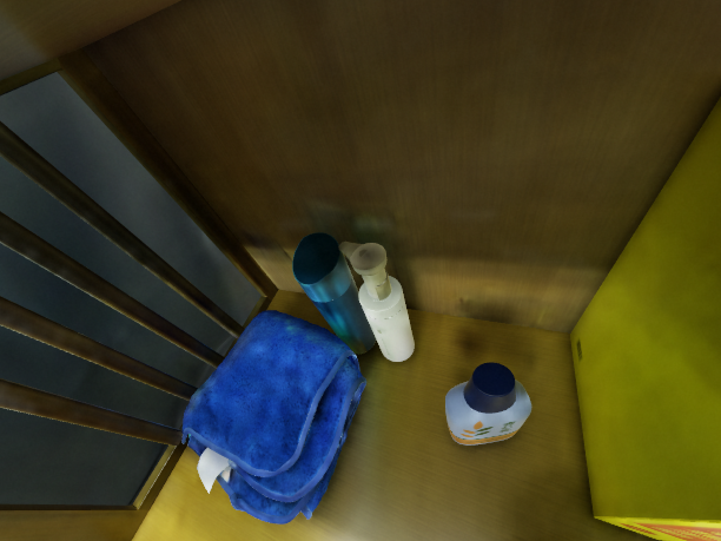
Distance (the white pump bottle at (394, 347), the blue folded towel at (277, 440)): 6.2 in
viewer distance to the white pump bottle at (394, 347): 12.8 in
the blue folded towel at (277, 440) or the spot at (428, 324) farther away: The spot at (428, 324)
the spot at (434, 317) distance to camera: 15.3 in
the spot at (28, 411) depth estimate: 8.8 in
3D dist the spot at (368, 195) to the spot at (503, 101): 4.9 in
